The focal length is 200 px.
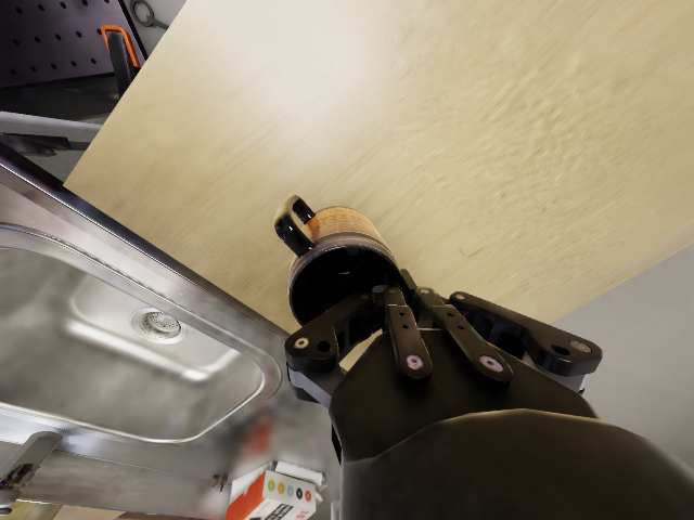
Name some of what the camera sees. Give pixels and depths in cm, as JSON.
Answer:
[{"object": "faucet spout", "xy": [11, 483], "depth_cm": 21.3}, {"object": "sink strainer", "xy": [171, 327], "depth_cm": 51.6}]

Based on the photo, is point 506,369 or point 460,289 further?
point 460,289

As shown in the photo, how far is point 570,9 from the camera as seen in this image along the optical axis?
0.614 feet

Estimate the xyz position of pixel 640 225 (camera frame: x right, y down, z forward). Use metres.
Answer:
(0.456, -0.053, 0.314)

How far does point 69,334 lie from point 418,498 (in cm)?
73.0

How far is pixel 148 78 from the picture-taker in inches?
6.87

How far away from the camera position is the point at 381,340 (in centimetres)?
8.8

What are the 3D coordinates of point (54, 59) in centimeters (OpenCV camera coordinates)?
(-38.2, -26.3, 26.3)

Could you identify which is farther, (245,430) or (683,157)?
(245,430)

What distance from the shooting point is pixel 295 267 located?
137mm

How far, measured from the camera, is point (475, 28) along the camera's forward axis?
0.185 m

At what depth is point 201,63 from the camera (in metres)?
0.174

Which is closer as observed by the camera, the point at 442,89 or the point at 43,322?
the point at 442,89

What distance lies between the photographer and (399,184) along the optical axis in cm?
24.1

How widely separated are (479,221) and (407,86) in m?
0.188

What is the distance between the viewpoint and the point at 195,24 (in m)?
0.164

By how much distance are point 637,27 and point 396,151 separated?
0.257 metres

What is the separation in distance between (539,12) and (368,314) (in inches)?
12.40
